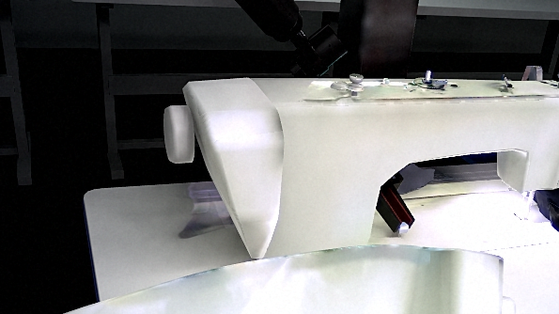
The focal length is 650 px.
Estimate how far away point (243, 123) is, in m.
0.756
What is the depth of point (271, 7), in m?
1.005
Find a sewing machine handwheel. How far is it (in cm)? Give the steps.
Position in the image: (175, 129)
Endpoints: (178, 105), (178, 163)
Size in the image = 163 - 105 = 58 px
Physical size ≈ 7.1 cm
Distance from the camera = focal length · physical size / size in the image = 650 · 7.1 / 58 = 79.6 cm
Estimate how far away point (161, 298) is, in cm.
44.3
